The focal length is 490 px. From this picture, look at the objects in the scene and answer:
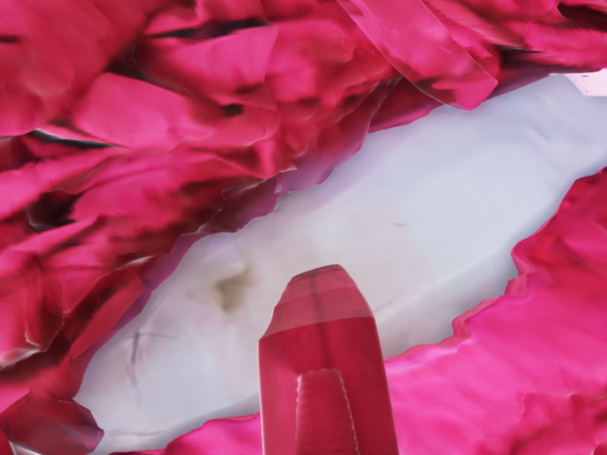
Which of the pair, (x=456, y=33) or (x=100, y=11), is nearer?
(x=100, y=11)

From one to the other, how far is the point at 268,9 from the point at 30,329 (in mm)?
168

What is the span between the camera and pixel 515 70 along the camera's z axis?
246 mm

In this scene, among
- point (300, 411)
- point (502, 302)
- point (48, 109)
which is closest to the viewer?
point (300, 411)

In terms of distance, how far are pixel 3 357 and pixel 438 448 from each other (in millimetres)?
190

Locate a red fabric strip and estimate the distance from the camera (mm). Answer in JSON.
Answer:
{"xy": [336, 364], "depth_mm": 93}

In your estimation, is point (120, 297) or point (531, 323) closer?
point (531, 323)

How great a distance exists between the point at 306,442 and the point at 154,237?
157 millimetres

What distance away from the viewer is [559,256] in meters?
0.237

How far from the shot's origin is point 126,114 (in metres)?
0.192

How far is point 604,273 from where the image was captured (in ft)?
0.705

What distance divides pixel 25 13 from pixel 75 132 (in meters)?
0.051

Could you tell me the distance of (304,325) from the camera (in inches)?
4.07

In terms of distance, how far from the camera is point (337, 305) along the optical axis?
0.392 ft

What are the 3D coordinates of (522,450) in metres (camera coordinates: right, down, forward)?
(0.092, 0.093, 0.203)

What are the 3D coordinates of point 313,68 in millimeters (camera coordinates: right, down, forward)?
(4, -69, 213)

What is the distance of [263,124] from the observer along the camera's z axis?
0.200 metres

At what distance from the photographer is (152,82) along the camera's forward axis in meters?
0.198
